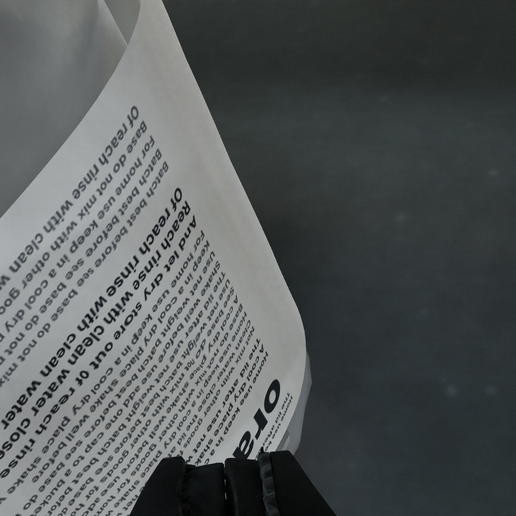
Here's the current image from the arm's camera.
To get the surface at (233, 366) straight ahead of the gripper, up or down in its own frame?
Down
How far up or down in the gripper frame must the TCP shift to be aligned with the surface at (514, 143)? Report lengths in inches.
Down: 0.7 inches
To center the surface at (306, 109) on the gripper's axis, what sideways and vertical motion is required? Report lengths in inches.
Right: 2.1 inches; down: 0.8 inches
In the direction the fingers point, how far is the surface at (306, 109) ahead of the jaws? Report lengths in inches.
Approximately 10.7 inches
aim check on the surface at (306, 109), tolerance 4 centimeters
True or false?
False
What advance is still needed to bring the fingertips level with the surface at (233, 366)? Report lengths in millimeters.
Approximately 48 millimeters
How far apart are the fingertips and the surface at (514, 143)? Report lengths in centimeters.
Approximately 25.3 centimeters
